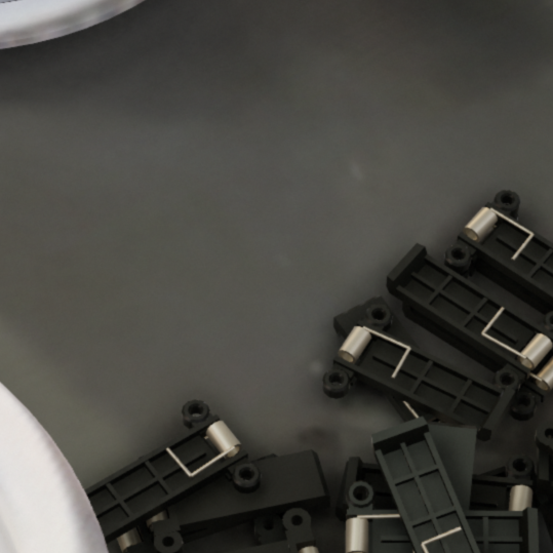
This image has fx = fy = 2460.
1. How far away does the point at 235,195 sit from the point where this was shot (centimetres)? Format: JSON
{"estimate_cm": 71.3}
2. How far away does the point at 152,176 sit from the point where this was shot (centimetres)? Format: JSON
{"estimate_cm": 71.6}
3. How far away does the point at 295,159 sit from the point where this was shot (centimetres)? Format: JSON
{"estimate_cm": 72.0}
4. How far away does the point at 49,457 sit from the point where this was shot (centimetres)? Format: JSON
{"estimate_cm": 49.1}
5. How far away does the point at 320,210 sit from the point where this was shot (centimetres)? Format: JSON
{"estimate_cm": 71.0}
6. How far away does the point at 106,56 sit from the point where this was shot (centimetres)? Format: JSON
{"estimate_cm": 74.1}
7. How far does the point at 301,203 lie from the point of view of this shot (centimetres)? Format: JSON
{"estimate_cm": 71.1}
